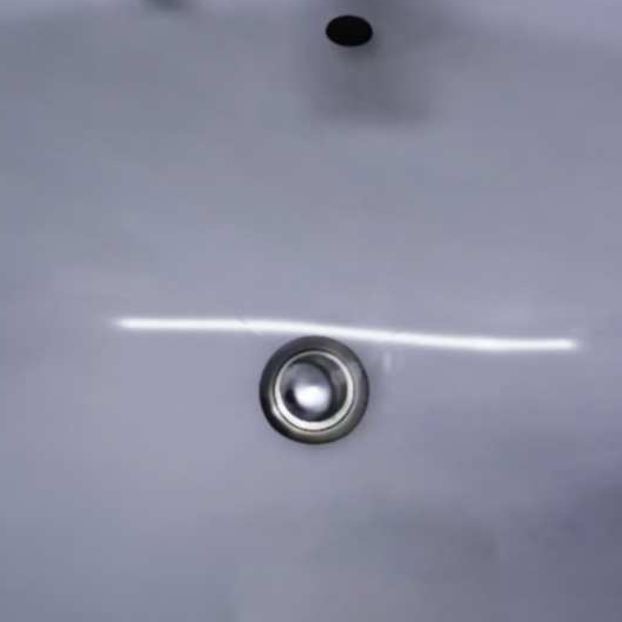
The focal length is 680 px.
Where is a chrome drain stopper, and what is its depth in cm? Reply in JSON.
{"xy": [315, 397], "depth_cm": 37.6}
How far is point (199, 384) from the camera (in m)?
0.39
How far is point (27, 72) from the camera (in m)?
0.34
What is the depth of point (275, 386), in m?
0.39
